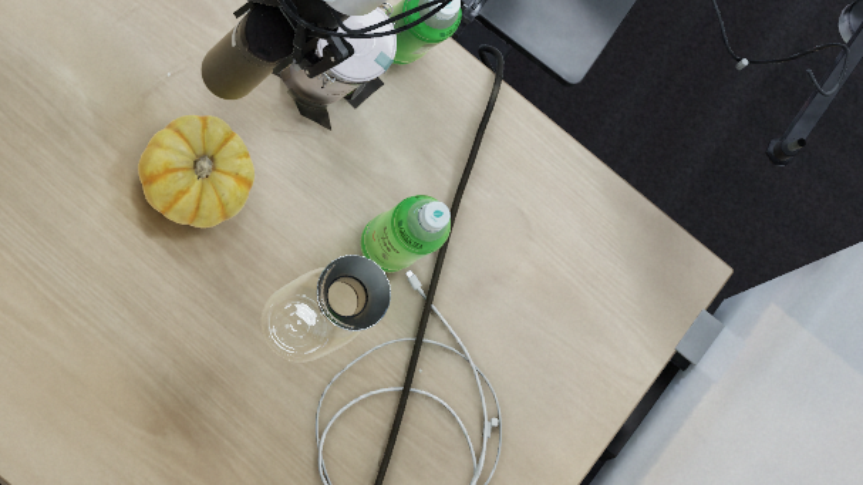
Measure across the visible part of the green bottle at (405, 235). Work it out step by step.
True size ≈ 6.3 cm
Endpoints: (390, 209), (419, 258)
Size in pixels = √((419 − 390)² + (258 − 209)²) = 57 px
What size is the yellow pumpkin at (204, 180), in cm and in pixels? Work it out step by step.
True size ≈ 12.7 cm
Endpoints: (156, 132), (237, 213)
Size in pixels = √((237 − 156)² + (213 − 132)²) = 115 px
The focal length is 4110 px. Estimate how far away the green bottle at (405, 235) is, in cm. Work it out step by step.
Distance from the camera = focal length × true size ÷ size in pixels = 4110 × 6.3 ÷ 57 = 454.3 cm
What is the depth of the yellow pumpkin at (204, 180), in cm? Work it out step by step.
Distance from the camera = focal length × true size ÷ size in pixels = 4110 × 12.7 ÷ 115 = 453.9 cm
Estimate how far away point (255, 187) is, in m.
4.65
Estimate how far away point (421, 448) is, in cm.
463.6
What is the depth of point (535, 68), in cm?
563.2
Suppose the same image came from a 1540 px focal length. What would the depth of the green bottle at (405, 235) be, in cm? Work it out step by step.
Distance from the camera = focal length × true size ÷ size in pixels = 1540 × 6.3 ÷ 57 = 170.2 cm
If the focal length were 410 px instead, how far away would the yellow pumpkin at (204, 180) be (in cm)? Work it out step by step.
Distance from the camera = focal length × true size ÷ size in pixels = 410 × 12.7 ÷ 115 = 45.3 cm
